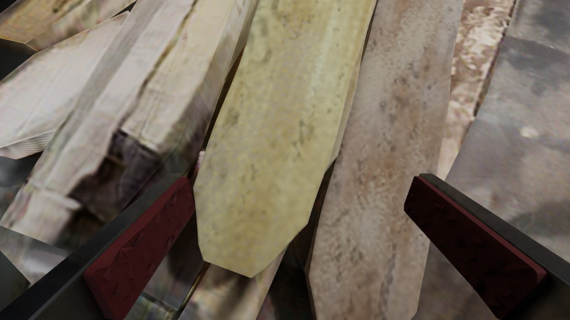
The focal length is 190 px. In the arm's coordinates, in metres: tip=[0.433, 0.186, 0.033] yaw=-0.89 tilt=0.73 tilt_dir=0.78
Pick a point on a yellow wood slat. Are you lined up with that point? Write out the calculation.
Yellow wood slat: at (241, 165)
Where the gripper would land if lowered vertically: (300, 202)
Offset right in the picture ≈ -0.038 m
Offset up in the picture ≈ 0.023 m
Picture right, in the arm's axes = (cos(yaw), sin(yaw)) = (cos(-0.89), sin(-0.89)) = (0.629, -0.777)
Picture up, in the arm's axes = (-sin(yaw), cos(yaw)) = (0.777, 0.629)
Move = offset right × picture right + offset up × picture up = -0.038 × (0.629, -0.777) + 0.023 × (0.777, 0.629) = (-0.006, 0.044) m
Goal = tip + move = (0.433, 0.186) + (-0.006, 0.044) = (0.427, 0.230) m
Distance to move = √((-0.006)² + 0.044²) = 0.044 m
Lined up (within 0.02 m)? 0.044 ≥ 0.02, so no
